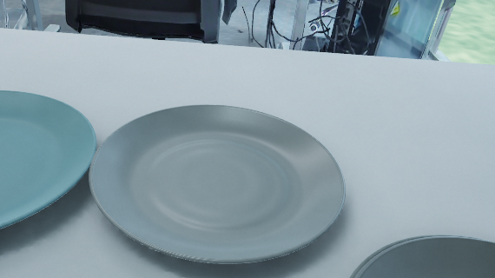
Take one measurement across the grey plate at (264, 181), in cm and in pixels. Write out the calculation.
Real size ≈ 17.9 cm
Edge pixels: (88, 174), (345, 193)
Size in pixels = sqrt((345 - 88)^2 + (193 - 174)^2) = 258 px
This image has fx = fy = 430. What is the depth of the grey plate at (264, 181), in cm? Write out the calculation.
Distance from the camera = focal length * real size / size in pixels = 430 * 17.9 / 258 = 29.8 cm
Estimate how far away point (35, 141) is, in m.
0.344
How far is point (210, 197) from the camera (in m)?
0.308
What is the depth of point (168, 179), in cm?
32.0
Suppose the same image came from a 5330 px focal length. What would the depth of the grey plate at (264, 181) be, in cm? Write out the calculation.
Distance from the camera = focal length * real size / size in pixels = 5330 * 17.9 / 258 = 369.8 cm
